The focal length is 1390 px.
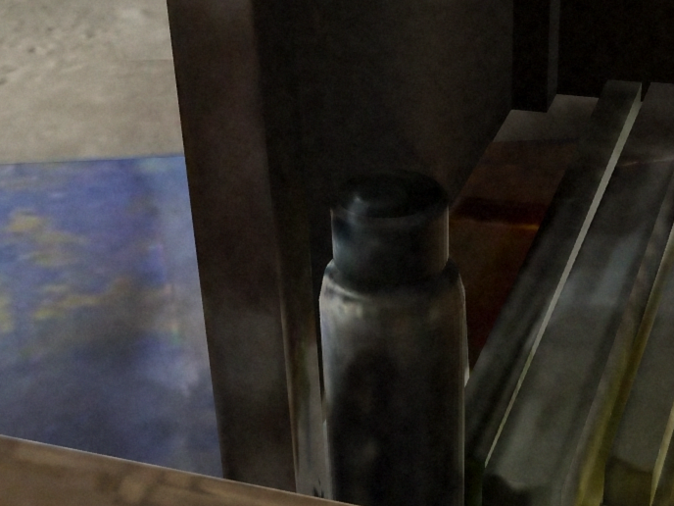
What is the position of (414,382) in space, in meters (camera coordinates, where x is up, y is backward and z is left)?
(-0.063, -0.675, -0.038)

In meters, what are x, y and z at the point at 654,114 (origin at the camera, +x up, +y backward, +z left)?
(0.114, -1.158, -0.261)

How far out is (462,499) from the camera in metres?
0.743

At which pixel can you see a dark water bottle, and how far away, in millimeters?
[417,359], 669 millimeters

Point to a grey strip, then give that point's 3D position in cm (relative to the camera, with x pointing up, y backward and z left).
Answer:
(575, 336), at (-5.3, -87.7, -14.9)

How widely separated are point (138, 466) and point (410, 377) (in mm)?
320

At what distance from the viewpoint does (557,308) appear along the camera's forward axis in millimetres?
907

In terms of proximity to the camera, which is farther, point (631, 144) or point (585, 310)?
point (631, 144)

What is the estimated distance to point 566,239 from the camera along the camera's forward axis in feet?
3.315

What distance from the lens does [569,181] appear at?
42.86 inches

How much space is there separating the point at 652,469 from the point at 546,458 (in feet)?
0.197

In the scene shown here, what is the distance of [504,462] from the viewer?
2.533 ft

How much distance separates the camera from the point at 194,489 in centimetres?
35.7

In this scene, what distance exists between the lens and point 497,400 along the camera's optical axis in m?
0.844

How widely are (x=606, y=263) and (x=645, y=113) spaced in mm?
250

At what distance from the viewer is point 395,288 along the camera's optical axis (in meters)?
0.657

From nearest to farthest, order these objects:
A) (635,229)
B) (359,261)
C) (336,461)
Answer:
(359,261)
(336,461)
(635,229)

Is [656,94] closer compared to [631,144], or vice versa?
[631,144]

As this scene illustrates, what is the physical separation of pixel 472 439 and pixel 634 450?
0.300 feet
